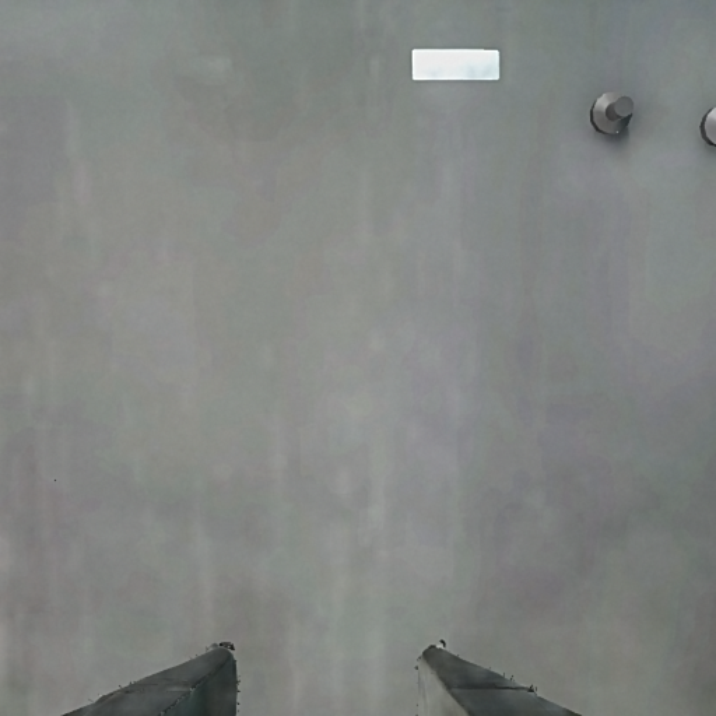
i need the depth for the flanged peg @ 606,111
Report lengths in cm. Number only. 13.6
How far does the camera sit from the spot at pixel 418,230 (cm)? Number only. 14.3
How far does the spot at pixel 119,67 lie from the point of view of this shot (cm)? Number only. 13.7
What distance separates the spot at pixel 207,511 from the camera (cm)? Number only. 15.3
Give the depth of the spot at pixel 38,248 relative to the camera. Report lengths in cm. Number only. 14.3
